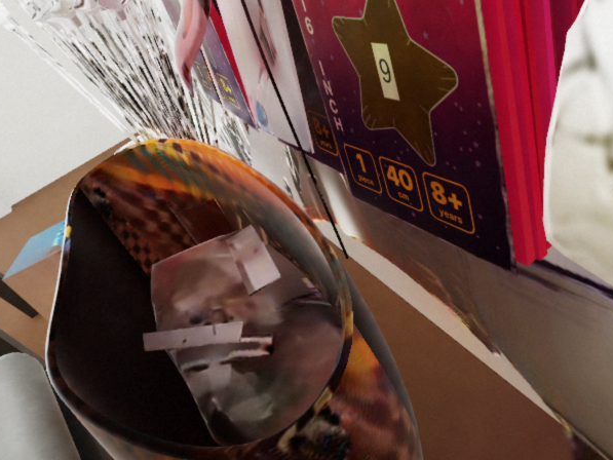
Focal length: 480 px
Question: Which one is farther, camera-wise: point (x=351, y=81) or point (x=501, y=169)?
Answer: Point (x=351, y=81).

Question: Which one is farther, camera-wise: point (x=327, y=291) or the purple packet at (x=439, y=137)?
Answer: Point (x=327, y=291).

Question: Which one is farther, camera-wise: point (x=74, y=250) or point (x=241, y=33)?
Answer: Point (x=74, y=250).

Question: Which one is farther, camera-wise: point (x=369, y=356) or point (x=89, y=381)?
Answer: Point (x=89, y=381).

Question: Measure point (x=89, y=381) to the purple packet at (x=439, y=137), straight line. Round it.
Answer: 19 in.

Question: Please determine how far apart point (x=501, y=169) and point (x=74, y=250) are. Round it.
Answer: 21 in.

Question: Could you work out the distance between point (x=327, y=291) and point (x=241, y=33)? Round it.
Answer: 15 in.

